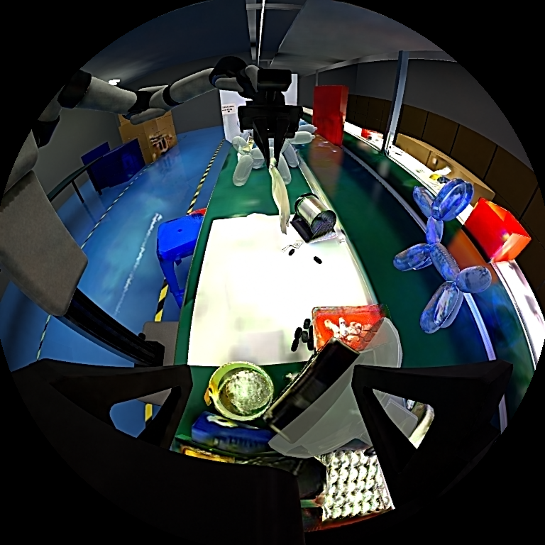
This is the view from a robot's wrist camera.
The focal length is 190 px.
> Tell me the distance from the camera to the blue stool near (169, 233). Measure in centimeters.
99.1cm
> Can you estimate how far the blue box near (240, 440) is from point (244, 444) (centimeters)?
0.8cm
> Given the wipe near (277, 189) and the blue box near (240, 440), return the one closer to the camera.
the blue box
